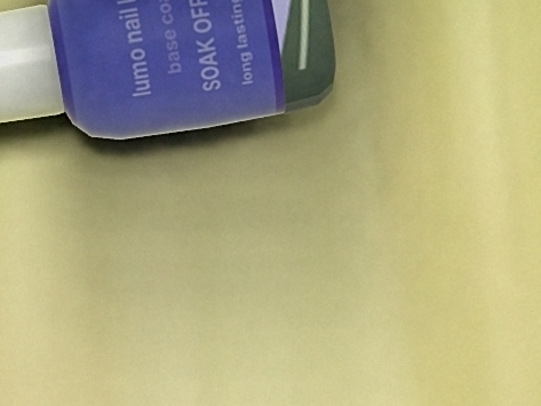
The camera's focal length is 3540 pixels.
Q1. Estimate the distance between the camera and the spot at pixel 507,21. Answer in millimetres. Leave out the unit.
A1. 573

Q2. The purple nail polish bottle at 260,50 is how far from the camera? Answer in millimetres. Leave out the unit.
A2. 543

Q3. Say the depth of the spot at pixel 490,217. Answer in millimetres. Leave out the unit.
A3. 566

